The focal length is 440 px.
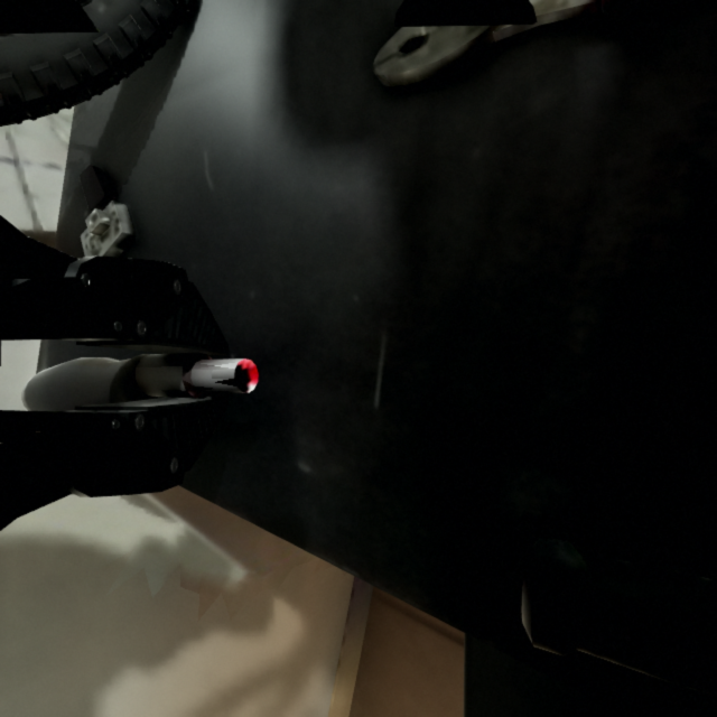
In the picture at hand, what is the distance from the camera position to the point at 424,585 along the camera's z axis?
18.6cm

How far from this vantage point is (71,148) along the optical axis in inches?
13.43

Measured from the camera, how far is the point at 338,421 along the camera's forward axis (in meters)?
0.210

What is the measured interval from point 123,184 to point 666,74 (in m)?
0.311

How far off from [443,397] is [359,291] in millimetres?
64

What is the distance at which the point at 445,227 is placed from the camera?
18.8 cm

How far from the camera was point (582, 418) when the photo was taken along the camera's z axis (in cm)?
15.9

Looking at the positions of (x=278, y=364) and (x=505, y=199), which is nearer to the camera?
(x=505, y=199)

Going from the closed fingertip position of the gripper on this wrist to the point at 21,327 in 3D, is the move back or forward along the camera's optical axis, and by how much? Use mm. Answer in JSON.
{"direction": "back", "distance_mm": 112}

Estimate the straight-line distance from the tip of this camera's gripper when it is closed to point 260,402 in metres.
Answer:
0.042

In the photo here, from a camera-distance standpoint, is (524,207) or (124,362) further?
(124,362)

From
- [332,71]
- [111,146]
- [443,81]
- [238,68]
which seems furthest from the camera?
[111,146]

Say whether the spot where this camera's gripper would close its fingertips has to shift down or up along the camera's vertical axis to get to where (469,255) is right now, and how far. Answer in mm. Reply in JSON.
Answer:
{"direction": "up", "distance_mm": 51}

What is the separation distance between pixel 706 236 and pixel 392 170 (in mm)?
123

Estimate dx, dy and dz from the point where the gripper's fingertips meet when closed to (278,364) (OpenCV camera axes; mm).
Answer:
(32, -5, 27)

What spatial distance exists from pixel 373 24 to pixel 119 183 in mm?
204

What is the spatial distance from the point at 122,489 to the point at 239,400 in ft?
0.388

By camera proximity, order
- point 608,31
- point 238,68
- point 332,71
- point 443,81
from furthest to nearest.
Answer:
point 238,68, point 332,71, point 443,81, point 608,31

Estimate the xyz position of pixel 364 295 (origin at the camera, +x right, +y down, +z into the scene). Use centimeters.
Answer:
(0.3, -3.0, 20.6)

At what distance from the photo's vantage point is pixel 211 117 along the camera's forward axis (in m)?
0.264

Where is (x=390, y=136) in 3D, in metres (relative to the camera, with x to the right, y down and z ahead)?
(0.015, -0.103, 0.203)

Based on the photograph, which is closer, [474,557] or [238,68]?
[474,557]

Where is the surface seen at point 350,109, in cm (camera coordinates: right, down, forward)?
(-0.4, -12.2, 21.5)

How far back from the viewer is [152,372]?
0.185 m

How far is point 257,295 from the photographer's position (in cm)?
23.9

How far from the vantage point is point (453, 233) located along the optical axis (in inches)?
7.33

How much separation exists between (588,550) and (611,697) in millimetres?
49
